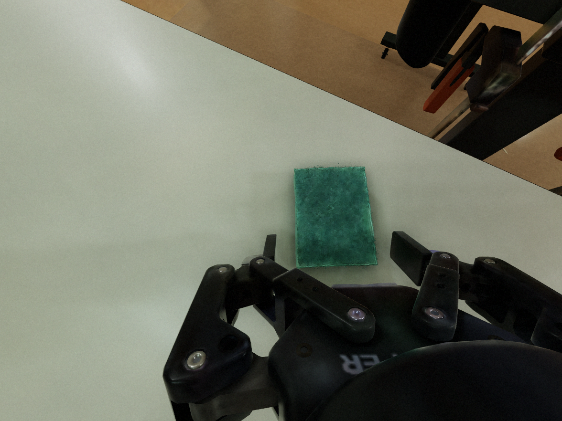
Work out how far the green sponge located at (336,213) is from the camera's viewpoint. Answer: Approximately 16.6 cm.
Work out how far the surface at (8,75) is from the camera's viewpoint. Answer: Approximately 23.6 cm.
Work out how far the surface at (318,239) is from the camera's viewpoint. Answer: Approximately 16.0 cm.
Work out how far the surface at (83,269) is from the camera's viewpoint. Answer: Approximately 17.7 cm.
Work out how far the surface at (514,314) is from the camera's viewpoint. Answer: Approximately 8.6 cm.
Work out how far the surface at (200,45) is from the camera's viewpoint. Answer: Approximately 24.7 cm.
